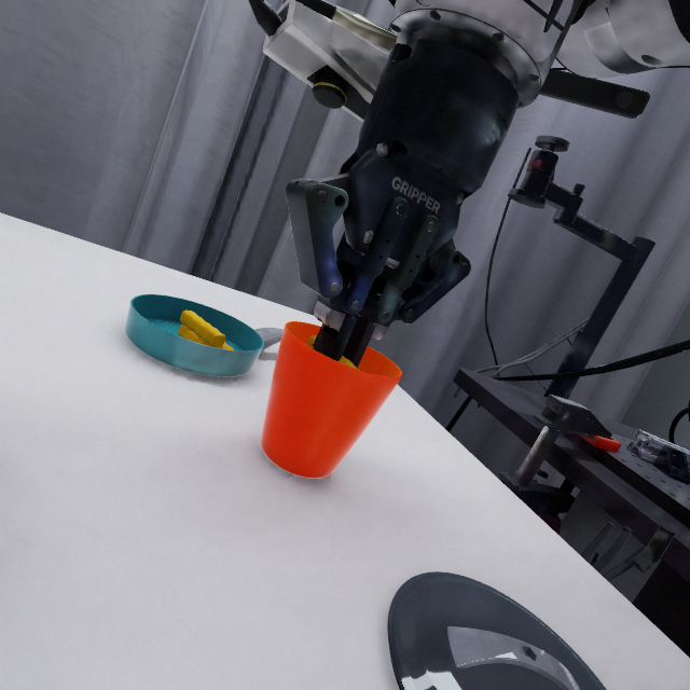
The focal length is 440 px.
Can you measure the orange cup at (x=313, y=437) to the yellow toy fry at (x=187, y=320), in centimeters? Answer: 19.6
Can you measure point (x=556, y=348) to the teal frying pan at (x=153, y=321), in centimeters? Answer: 173.8
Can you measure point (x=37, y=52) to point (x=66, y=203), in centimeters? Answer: 29.5
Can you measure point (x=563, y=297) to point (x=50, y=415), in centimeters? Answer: 183.8
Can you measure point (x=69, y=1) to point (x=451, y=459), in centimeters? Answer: 114.3
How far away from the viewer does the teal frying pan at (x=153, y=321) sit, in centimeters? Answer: 40.8
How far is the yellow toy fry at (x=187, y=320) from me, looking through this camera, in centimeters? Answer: 39.0
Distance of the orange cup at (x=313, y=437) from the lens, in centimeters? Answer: 25.4
